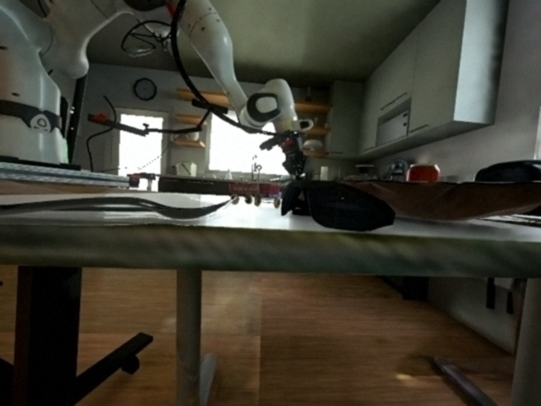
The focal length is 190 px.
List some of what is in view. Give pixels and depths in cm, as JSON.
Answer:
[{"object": "black sunglasses", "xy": [329, 205], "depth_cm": 16.7}]

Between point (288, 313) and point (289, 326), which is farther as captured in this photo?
point (288, 313)

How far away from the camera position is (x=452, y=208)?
25.6 centimetres

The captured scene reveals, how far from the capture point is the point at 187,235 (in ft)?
0.467

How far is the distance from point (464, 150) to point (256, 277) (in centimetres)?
214.0

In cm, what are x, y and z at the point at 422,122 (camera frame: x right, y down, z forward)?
(137.3, -73.0, 171.8)

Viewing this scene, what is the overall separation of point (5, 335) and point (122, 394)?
0.763 meters

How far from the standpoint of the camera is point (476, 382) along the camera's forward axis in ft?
2.694

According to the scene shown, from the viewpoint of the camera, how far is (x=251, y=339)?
3.220 feet

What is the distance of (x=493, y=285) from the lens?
42.18 inches

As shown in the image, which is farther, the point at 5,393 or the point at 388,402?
the point at 388,402

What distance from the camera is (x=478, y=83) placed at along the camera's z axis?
143.2 cm

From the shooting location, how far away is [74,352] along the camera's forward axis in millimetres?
555

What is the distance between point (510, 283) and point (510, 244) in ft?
4.590

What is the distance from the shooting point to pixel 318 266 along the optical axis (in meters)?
0.153

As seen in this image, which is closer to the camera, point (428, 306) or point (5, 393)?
point (5, 393)

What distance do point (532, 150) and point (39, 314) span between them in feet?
8.194

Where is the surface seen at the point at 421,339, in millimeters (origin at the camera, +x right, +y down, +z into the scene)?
(841, 761, 1058)
